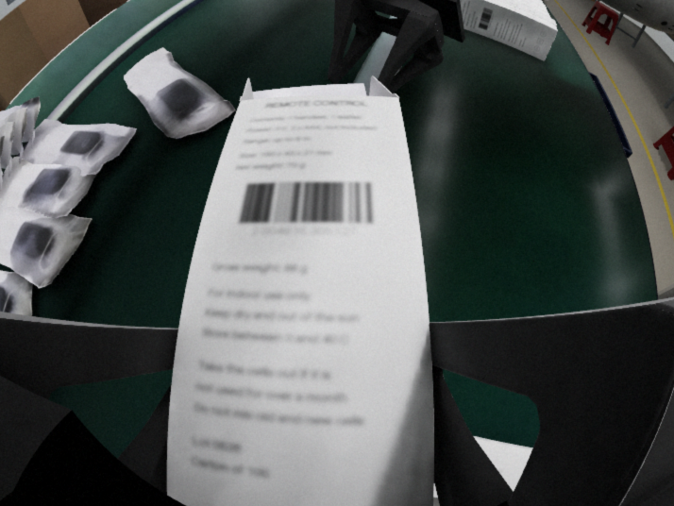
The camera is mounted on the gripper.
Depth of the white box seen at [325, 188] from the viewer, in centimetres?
8.6 centimeters
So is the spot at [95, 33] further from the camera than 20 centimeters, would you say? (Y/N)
Y
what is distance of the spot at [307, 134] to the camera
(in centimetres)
9.6 centimeters
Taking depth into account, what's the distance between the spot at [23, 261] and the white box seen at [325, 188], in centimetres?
32.7 centimeters
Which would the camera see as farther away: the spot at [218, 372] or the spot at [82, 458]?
The spot at [218, 372]
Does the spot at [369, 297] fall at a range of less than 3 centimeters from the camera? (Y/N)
N
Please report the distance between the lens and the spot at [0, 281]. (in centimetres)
18.9 centimeters
